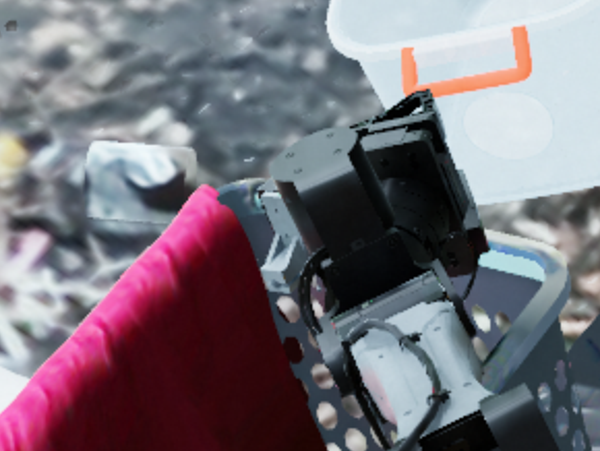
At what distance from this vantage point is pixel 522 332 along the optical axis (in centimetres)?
170.7

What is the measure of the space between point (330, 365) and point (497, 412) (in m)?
0.23

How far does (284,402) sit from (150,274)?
7.09 inches

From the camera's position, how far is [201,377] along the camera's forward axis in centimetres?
194.5

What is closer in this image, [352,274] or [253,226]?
[352,274]

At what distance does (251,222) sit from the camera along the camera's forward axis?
6.424 feet

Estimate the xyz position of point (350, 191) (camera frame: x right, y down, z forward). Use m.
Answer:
(0.029, -0.020, 1.498)

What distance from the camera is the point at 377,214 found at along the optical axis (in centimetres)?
153.0

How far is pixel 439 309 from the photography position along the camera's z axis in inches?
56.83

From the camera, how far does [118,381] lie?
1889 mm

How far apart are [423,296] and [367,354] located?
0.06 meters

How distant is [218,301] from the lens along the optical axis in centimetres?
194.9

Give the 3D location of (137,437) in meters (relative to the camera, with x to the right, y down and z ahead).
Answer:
(-0.120, 0.156, 1.912)

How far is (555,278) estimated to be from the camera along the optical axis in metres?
1.73

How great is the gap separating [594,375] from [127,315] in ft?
1.60

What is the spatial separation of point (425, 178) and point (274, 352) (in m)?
0.41

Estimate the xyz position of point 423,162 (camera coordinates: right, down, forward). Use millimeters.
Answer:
(77, -39, 1613)

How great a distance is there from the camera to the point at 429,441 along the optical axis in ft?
4.24

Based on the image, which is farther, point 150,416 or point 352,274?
point 150,416

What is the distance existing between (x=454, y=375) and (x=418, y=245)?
0.23 metres
